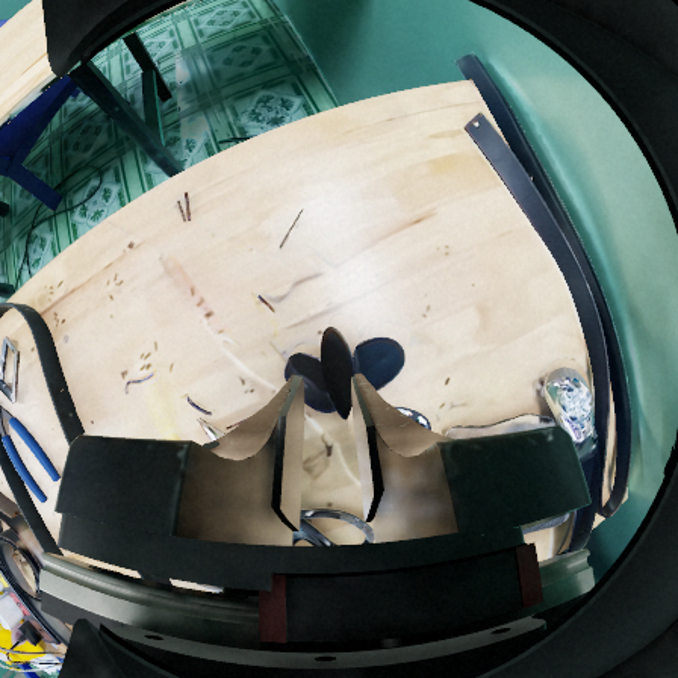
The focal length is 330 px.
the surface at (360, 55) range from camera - 49.3 centimetres
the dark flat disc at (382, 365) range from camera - 21.7 centimetres
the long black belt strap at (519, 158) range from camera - 23.4 centimetres
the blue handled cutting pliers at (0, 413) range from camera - 21.1 centimetres
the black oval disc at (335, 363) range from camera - 21.7 centimetres
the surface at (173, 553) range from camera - 2.7 centimetres
